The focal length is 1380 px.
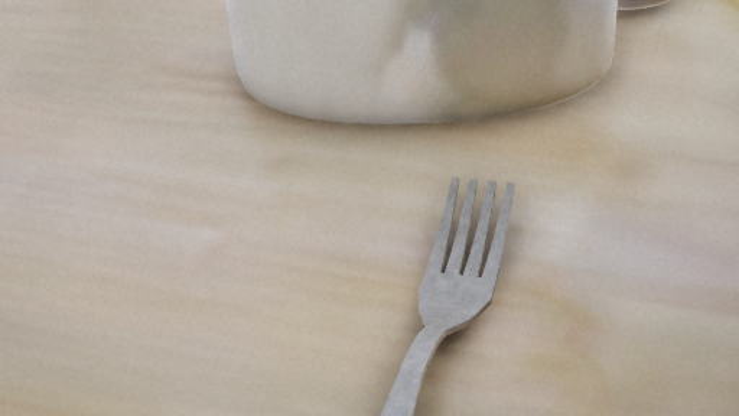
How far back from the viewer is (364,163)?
512 millimetres

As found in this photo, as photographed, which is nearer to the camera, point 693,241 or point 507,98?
point 693,241

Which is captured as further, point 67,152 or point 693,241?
point 67,152

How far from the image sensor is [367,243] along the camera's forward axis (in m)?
0.478

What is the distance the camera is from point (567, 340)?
17.00 inches

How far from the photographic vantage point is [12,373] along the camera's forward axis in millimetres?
449

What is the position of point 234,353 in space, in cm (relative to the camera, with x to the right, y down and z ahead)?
(-4.3, 4.7, 44.4)

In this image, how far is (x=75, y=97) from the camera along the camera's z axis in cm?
56.8

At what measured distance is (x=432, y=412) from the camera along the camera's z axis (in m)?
0.415

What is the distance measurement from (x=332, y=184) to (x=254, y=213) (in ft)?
0.101

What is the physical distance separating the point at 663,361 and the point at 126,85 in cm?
26.1

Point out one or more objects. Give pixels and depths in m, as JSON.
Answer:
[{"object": "metal fork", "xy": [438, 315], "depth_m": 0.440}]

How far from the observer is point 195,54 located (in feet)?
1.912

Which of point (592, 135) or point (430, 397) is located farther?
point (592, 135)

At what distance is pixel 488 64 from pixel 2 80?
213mm

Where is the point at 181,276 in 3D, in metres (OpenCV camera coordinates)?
(-0.065, 0.024, 0.476)

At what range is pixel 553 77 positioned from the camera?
1.699 ft

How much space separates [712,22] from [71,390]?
29.2cm
